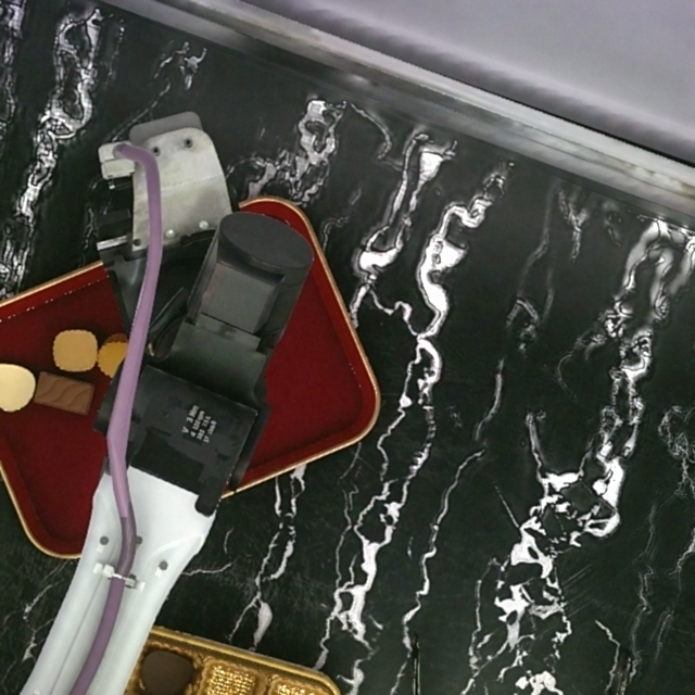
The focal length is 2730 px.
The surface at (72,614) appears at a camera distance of 1.43 m.
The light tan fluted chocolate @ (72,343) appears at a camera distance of 1.72 m.
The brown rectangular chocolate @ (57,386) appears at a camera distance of 1.72 m.
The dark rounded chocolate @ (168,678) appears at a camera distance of 1.71 m.
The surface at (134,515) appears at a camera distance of 1.43 m.
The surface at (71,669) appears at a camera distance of 1.42 m.
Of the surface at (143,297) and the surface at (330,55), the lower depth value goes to the surface at (143,297).
